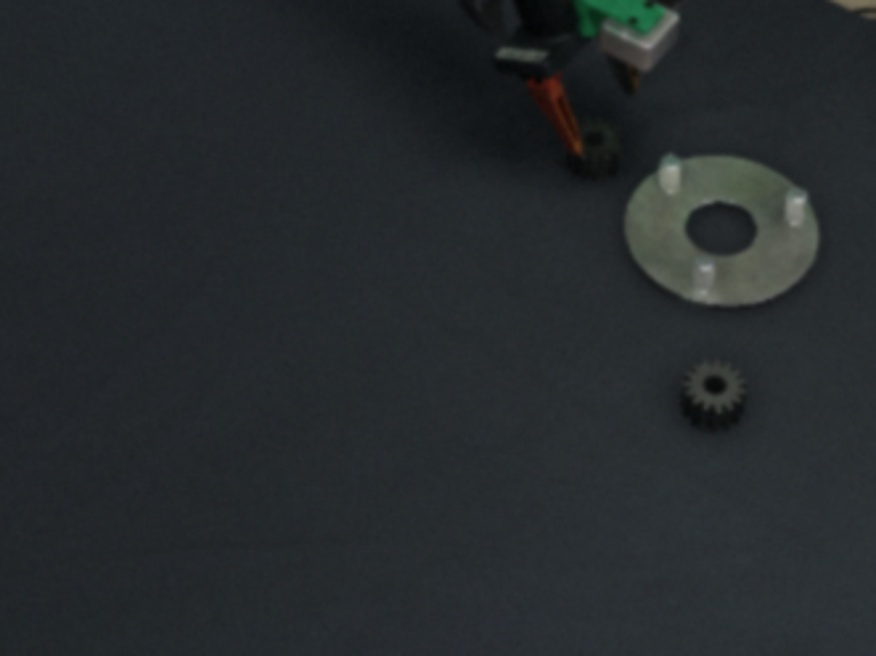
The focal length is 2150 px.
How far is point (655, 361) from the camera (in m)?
1.458
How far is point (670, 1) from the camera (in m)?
1.460
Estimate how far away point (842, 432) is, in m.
1.418
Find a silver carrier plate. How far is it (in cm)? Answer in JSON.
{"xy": [668, 220], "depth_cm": 153.2}
